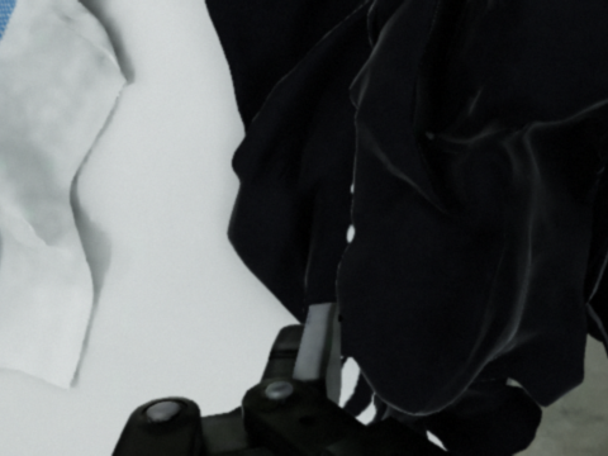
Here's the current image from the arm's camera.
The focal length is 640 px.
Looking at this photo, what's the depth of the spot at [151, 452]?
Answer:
0.096 metres.
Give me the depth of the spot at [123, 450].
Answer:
0.097 metres.
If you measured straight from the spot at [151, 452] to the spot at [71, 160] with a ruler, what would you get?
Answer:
0.304 metres.
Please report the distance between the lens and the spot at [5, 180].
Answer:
0.342 metres.
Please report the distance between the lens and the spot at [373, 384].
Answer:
0.278 metres.
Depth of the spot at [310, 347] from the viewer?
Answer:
0.128 metres.
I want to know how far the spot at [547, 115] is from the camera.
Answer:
0.242 metres.
